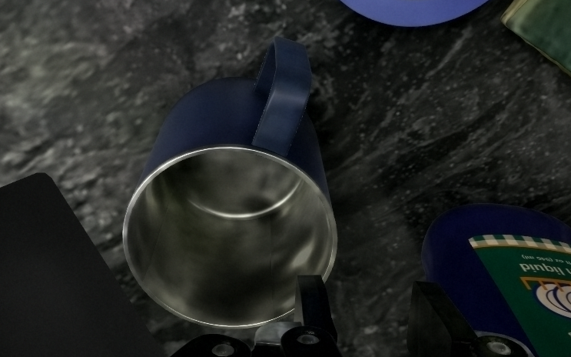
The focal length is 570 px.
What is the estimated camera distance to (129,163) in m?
0.32

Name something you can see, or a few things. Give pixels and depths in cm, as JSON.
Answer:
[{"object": "blue cup", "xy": [248, 199], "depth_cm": 32.4}]

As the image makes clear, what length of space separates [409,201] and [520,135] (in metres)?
0.07

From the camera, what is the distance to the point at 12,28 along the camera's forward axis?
0.28 m

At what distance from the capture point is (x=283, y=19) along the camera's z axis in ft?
0.94

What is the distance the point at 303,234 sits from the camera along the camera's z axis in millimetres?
283

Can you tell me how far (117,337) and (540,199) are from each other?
2.014 feet

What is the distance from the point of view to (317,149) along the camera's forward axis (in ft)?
0.90

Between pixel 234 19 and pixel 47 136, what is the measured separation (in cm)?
12.2

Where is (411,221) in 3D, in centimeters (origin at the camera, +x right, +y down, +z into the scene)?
(7.4, 2.5, 34.2)

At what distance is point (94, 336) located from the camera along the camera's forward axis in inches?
29.77

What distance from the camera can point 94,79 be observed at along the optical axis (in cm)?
29.7

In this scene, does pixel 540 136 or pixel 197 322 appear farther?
pixel 540 136

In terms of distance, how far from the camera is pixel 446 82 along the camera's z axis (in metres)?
0.30

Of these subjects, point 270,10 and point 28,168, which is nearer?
point 270,10

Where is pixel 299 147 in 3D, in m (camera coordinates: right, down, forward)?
(0.006, -0.013, 0.240)

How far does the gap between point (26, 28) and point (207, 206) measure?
13.3 centimetres

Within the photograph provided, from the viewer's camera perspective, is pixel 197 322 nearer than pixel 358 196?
Yes
